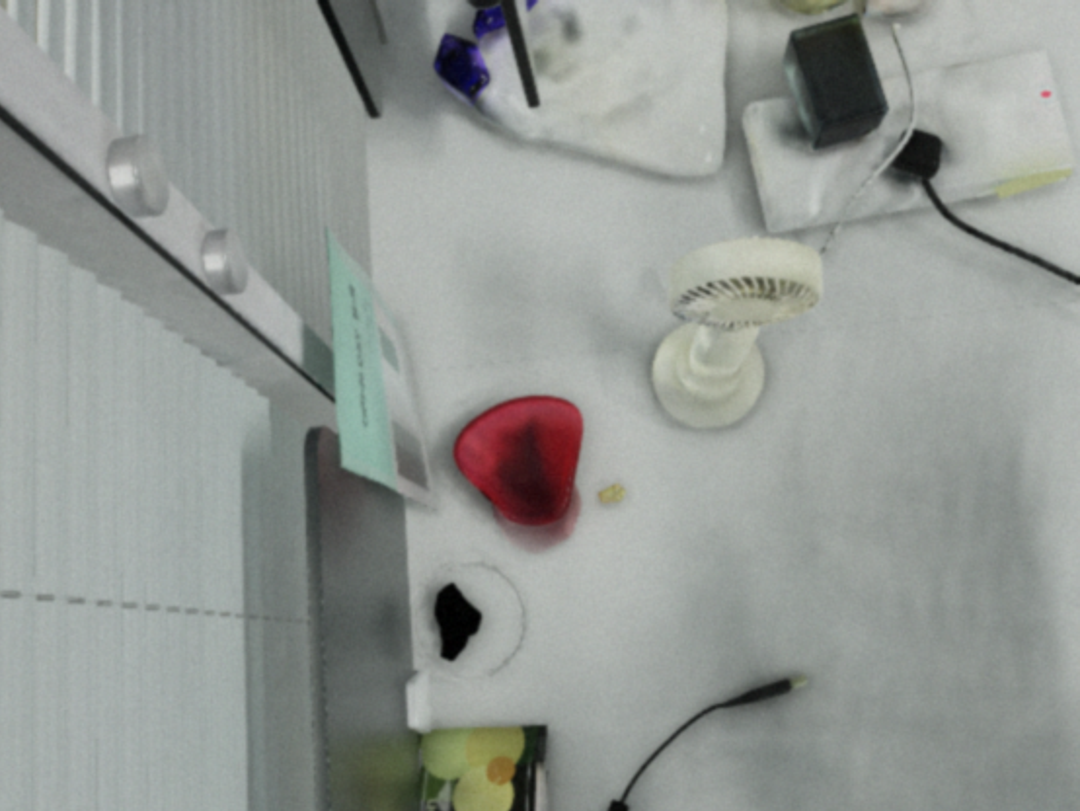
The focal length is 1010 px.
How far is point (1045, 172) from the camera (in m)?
0.741
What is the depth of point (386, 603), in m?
0.688
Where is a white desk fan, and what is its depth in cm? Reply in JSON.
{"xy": [751, 283], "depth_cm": 59.7}
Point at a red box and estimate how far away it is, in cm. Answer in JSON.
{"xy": [537, 494], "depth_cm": 75.7}
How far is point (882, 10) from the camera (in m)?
0.797
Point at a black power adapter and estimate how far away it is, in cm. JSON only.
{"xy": [835, 77], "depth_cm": 73.4}
